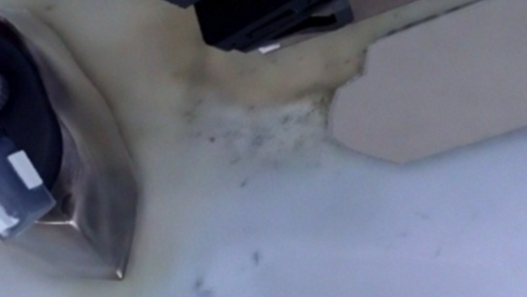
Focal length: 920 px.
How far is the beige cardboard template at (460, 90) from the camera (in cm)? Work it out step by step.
Actual size ~ 7.7 cm
Opposite edges: (437, 19), (478, 141)
Size in the image = sqrt((478 - 437)**2 + (141 - 19)**2) = 129 px
Depth = focal length * actual size / size in the image = 920 * 7.7 / 129 = 54.9 cm
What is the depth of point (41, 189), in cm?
45.2
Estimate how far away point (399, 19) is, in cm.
55.2
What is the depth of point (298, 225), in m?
0.515
